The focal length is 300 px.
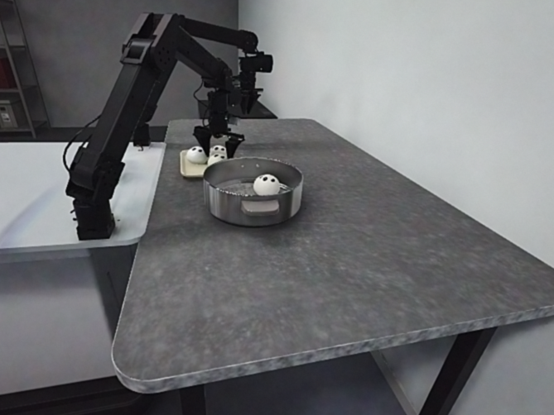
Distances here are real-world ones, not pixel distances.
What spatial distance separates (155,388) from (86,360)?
27.76 inches

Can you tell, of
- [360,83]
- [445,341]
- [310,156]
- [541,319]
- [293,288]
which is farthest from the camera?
[360,83]

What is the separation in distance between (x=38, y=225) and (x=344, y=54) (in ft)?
4.118

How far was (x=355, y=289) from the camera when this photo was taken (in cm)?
51.1

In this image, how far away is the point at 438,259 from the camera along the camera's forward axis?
59.9 centimetres

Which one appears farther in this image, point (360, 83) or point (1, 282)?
point (360, 83)

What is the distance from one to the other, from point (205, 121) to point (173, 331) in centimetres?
124.9

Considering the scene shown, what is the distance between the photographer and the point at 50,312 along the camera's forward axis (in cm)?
76.7

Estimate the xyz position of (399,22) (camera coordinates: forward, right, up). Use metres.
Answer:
(0.931, 0.386, 0.594)

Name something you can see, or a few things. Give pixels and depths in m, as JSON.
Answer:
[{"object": "silver pot", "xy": [238, 198], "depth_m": 0.610}]

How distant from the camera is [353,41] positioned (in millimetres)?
1197

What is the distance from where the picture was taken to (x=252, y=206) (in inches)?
23.37

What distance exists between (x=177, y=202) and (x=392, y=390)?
103.7cm

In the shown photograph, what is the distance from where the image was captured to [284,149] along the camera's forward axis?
1155mm

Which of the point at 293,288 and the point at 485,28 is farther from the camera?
the point at 485,28

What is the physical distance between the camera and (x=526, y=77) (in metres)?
0.606

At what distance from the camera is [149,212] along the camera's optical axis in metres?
0.678

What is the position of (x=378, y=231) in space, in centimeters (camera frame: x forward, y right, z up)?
(67.6, 22.4, -4.9)
